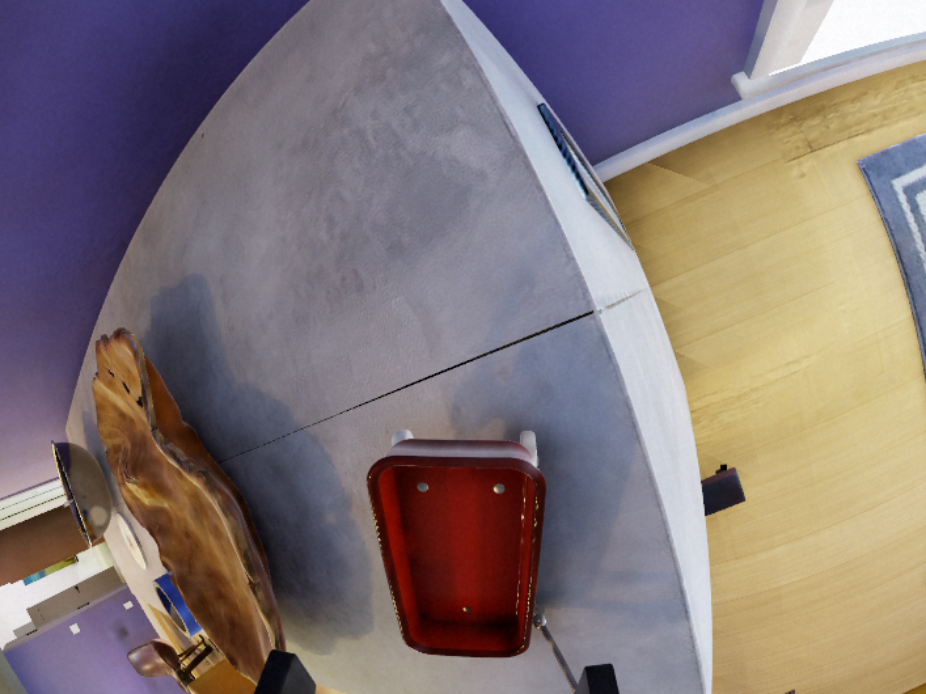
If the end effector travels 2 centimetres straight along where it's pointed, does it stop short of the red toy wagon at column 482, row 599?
yes
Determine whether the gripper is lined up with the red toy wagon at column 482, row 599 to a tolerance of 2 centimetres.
no
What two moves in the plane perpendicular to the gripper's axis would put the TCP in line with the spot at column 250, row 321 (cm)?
The sideways and vertical offset from the gripper's axis to the spot at column 250, row 321 is 11.8 centimetres to the left and 5.9 centimetres up.
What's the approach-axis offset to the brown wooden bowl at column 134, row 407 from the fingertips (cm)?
The fingertips would come level with the brown wooden bowl at column 134, row 407 after a forward move of 17.2 centimetres.
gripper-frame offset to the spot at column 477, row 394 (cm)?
To touch the spot at column 477, row 394, the robot must shift its gripper 1.0 centimetres to the right, 4.4 centimetres up and 8.2 centimetres forward.
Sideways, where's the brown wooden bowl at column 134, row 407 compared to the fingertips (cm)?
The horizontal offset in the image from the tool tip to the brown wooden bowl at column 134, row 407 is 27.7 centimetres to the left.
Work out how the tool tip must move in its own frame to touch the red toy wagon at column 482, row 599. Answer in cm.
The TCP reaches the red toy wagon at column 482, row 599 after a tool-frame translation of 1.2 centimetres to the right, 2.9 centimetres down and 4.5 centimetres forward.
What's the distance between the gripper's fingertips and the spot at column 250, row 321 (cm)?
Measured at the fingertips, my distance to the spot at column 250, row 321 is 19.4 centimetres.
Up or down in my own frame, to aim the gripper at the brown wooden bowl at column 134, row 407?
In the gripper's own frame, pointing straight at the brown wooden bowl at column 134, row 407 requires the gripper to move down.
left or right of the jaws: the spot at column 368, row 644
In the photo, the spot at column 368, row 644 is found to the left of the gripper.
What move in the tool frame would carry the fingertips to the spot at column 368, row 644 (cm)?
The hand-frame displacement from the fingertips to the spot at column 368, row 644 is 6.3 centimetres to the left, 14.4 centimetres down and 8.6 centimetres forward.
